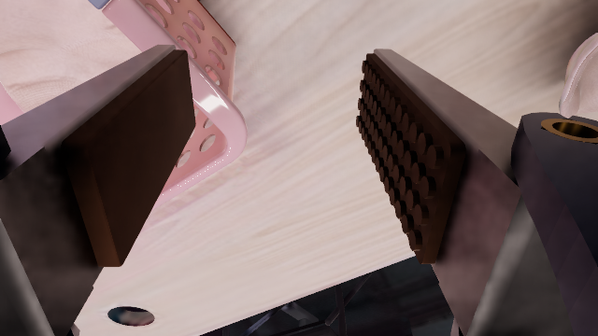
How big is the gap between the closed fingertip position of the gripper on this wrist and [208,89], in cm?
3.5

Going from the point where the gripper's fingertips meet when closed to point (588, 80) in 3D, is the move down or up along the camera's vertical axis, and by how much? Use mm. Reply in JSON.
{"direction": "up", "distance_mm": 26}

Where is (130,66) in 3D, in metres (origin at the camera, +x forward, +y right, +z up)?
(0.070, -0.032, 0.019)

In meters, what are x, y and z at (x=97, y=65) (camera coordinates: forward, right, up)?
(0.195, -0.107, 0.054)

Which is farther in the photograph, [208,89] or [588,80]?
[588,80]

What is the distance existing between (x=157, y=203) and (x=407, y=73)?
12.5cm

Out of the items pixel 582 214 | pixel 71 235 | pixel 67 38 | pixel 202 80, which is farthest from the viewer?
pixel 67 38

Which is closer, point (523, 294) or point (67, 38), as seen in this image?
point (523, 294)

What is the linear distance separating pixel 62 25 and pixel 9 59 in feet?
0.13

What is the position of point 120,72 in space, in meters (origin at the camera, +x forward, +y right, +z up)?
(0.067, -0.033, 0.017)

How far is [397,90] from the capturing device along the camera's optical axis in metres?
0.07

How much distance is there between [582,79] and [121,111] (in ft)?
0.74

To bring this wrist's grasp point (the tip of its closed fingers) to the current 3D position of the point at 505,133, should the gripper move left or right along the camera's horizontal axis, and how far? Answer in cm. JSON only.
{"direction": "right", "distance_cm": 3.2}

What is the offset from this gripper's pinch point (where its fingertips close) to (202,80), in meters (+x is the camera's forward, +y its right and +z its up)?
(0.023, -0.025, 0.008)

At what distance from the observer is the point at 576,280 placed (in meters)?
0.02

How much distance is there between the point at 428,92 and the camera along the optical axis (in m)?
0.06

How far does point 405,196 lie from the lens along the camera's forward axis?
2.46 inches

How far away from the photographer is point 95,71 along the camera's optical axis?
0.643 feet

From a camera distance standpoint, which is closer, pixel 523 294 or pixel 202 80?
pixel 523 294

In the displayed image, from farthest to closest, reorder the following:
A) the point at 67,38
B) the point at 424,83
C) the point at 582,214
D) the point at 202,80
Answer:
1. the point at 67,38
2. the point at 202,80
3. the point at 424,83
4. the point at 582,214

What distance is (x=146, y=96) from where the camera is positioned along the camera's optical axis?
0.06 metres

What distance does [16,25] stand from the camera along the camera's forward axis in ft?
0.56

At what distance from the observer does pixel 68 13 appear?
0.18 m

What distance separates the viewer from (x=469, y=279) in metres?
0.04

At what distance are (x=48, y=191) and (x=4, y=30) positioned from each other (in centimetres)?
18.1

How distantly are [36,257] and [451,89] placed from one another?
0.06m

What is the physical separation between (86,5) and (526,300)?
8.12 inches
